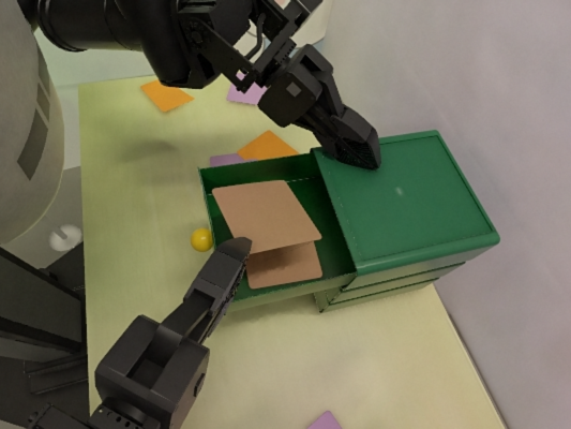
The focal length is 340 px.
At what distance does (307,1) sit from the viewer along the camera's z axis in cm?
41.6

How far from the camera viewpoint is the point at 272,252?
45.5 cm

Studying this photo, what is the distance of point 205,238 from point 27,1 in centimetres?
41.6

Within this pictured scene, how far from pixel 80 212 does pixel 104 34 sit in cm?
118.8

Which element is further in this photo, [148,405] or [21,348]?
[21,348]

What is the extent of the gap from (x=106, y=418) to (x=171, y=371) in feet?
0.140

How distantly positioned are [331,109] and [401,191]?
0.143 meters

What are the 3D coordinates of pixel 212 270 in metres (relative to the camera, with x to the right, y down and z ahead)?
(-0.059, 0.046, 0.278)

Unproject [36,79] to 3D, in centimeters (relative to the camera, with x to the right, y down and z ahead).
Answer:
(-20.1, -10.9, 27.3)

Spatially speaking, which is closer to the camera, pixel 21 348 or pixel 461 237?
pixel 461 237

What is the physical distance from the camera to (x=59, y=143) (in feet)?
1.018

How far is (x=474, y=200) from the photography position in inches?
17.75

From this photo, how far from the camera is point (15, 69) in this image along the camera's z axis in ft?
0.768

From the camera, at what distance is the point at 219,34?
0.341 meters

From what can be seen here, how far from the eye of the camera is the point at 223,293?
268mm

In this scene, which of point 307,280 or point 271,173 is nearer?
point 307,280

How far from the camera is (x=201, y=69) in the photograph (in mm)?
403
